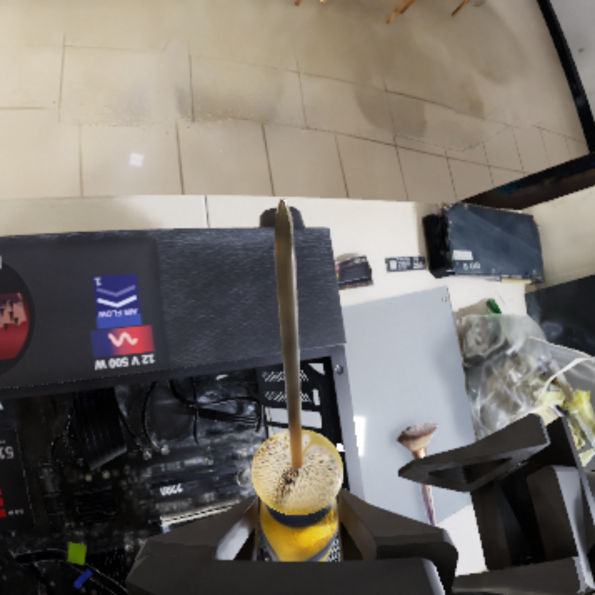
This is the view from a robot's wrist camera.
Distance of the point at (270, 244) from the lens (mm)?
372 millimetres.
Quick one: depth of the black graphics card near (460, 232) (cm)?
70.2 centimetres.
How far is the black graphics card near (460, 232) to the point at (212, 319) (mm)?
481 millimetres.
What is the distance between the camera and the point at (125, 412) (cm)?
46.9 centimetres.
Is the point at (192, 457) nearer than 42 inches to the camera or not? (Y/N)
Y.
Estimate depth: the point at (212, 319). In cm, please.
34.1 centimetres.
